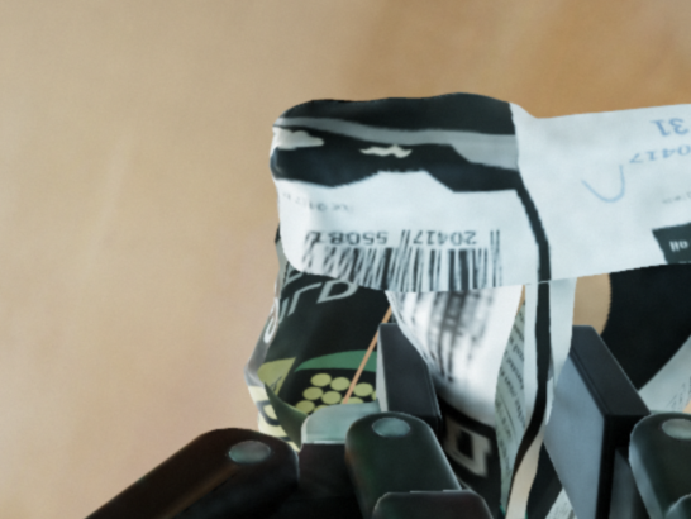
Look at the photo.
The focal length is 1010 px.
### How far does pixel [530, 271] lie from the point of view of this shot? Tell me briefly.
Pixel [530, 271] is at a depth of 0.139 m.

### Could you estimate how much farther pixel [296, 60] is from the camera than pixel [266, 404]? Answer in a sentence.
The offset in depth of pixel [296, 60] relative to pixel [266, 404] is 0.167 m.

### Estimate the distance from the camera to pixel [122, 38]. Answer in a sentence.
Relative to the camera, pixel [122, 38] sits at a depth of 0.369 m.

### Depth of pixel [661, 325] from the viewer? Tell me briefly.
The depth at pixel [661, 325] is 0.210 m.

### What's the range from the camera to pixel [360, 46]? Answer in a sentence.
The estimated depth of pixel [360, 46] from the camera is 0.365 m.

### What is the distance between pixel [360, 46] and pixel [266, 404], measured point to point? Answer in a sentence.
The actual distance between pixel [360, 46] and pixel [266, 404] is close to 0.196 m.

### What's the range from the camera to pixel [516, 358]? Tell me briefly.
The range from the camera to pixel [516, 358] is 0.191 m.

### How far apart, point to point, are pixel [661, 325] and pixel [530, 271]? Answer in a sentence.
The segment joining pixel [661, 325] and pixel [530, 271] has a length of 0.083 m.

